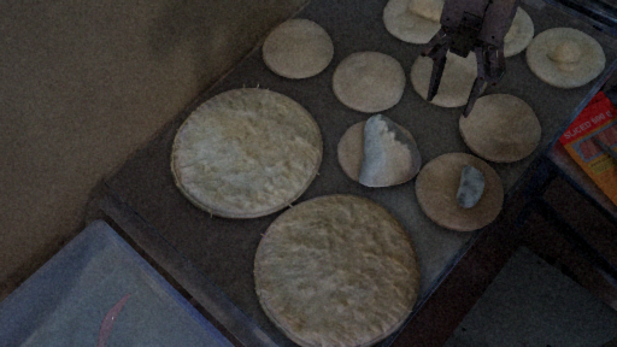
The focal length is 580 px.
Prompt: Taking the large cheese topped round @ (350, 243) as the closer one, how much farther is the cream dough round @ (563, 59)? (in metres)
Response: 0.154 m

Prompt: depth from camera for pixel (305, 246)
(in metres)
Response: 1.024 m

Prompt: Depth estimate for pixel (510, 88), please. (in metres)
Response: 1.172 m

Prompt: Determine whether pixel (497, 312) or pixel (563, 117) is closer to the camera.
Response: pixel (563, 117)

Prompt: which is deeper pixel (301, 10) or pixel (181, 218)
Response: pixel (301, 10)

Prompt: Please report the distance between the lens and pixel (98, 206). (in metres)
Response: 1.192 m

